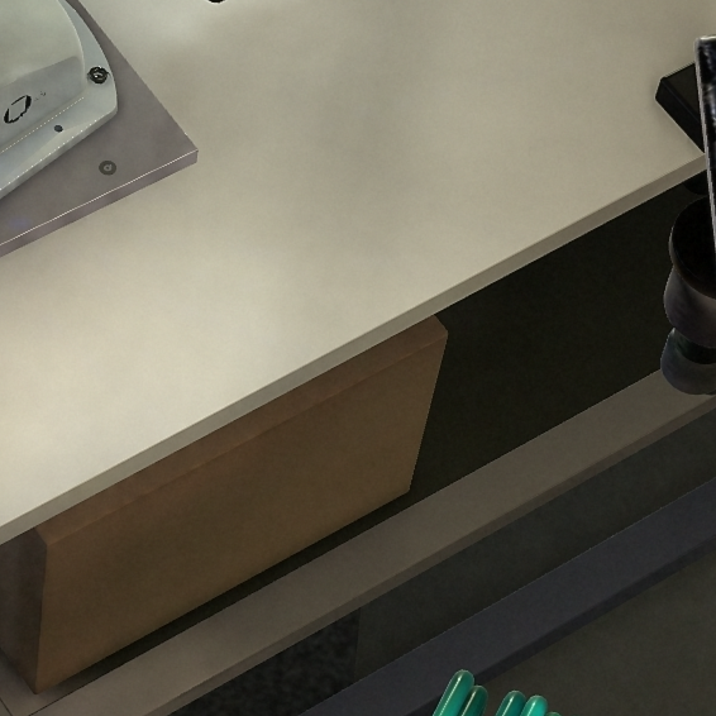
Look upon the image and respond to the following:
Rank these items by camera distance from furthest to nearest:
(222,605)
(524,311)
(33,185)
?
(524,311)
(222,605)
(33,185)

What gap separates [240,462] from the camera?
2.366 meters

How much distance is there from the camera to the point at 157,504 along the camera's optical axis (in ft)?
7.655

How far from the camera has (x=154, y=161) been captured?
2.220 meters

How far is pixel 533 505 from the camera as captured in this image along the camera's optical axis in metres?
2.623

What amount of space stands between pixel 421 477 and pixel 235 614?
19.9cm

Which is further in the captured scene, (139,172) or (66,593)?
(66,593)

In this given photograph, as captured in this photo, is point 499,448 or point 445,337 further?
point 499,448

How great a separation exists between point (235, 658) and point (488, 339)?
371mm

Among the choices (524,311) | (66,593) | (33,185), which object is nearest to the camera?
(33,185)

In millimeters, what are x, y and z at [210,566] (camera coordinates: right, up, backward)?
(-111, -157, -2474)

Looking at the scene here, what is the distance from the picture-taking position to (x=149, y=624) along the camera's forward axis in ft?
8.162

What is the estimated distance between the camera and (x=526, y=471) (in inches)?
103.28

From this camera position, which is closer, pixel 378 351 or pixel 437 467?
pixel 378 351

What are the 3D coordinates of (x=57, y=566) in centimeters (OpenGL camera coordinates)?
(-21.2, -14.7, -231.1)

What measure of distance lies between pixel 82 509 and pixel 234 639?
258 mm

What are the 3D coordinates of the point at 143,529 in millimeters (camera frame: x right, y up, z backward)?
(-154, -123, -2352)

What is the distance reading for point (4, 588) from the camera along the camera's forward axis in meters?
2.404

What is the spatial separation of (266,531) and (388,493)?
13.2 cm

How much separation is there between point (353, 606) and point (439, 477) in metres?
0.134

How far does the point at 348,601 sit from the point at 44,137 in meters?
0.514

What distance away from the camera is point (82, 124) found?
7.284 feet

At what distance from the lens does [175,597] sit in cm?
247.9
